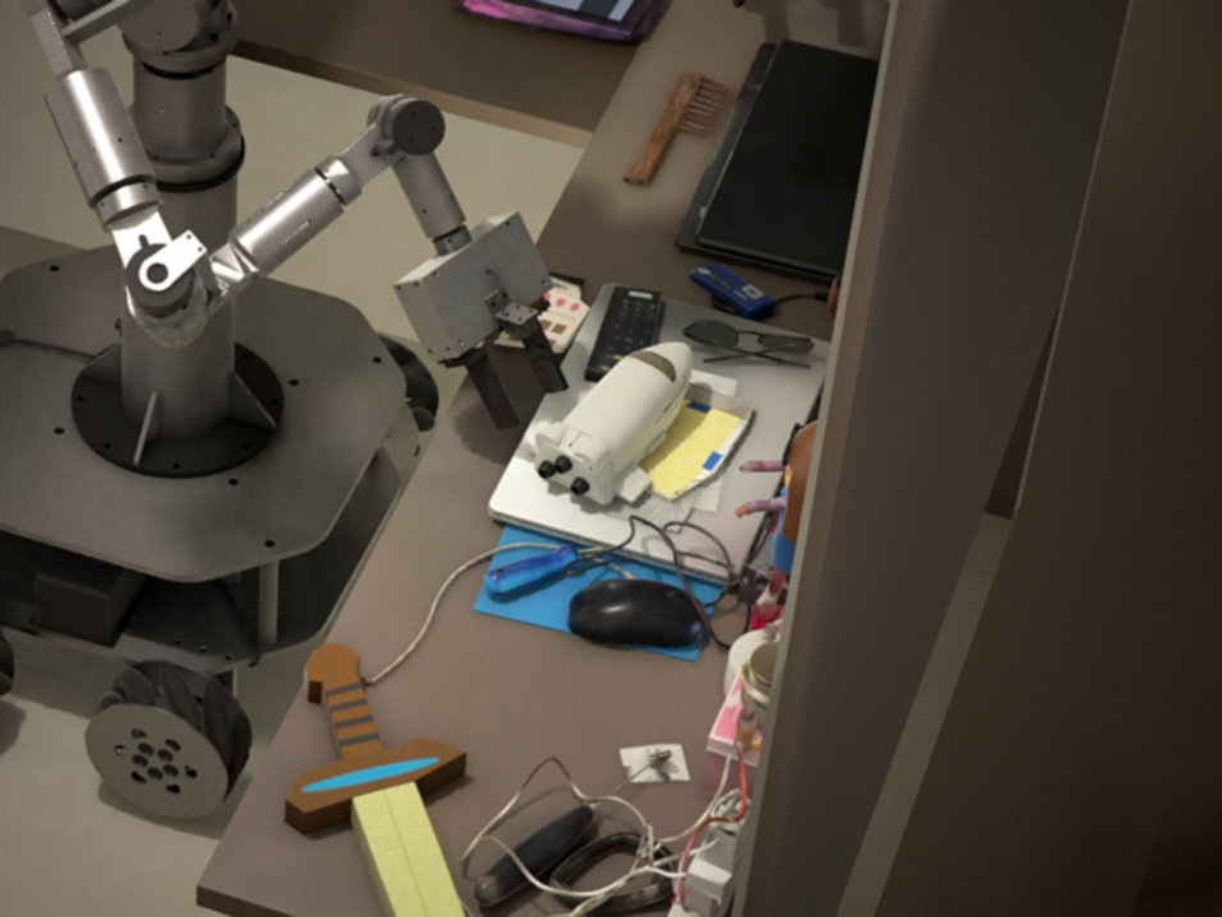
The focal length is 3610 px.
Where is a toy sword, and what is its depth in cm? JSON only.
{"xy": [386, 803], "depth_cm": 312.7}
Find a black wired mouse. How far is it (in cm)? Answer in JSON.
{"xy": [623, 622], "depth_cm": 330.3}
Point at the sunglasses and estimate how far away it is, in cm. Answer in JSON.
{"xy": [709, 336], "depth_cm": 359.2}
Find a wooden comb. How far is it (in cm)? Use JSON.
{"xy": [674, 108], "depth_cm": 392.0}
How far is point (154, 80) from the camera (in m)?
3.866
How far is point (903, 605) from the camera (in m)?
3.421
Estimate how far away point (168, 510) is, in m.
4.115
